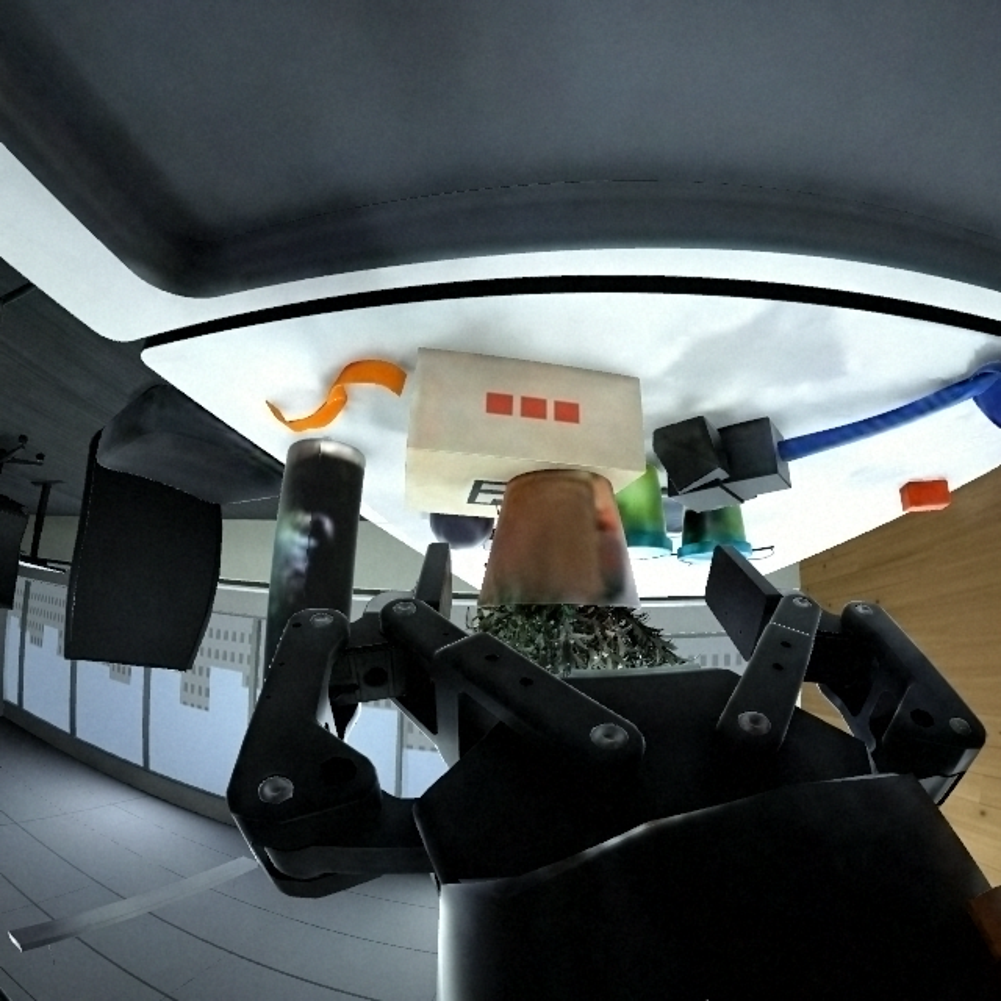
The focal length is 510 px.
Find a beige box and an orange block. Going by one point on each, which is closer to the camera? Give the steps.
Beige box: at (599, 416), depth ≈ 27.9 cm
Orange block: at (914, 499), depth ≈ 42.5 cm
Depths: 27.9 < 42.5
Closer to the camera: beige box
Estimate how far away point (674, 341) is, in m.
0.252
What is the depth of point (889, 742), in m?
0.072
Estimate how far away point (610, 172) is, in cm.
13.9
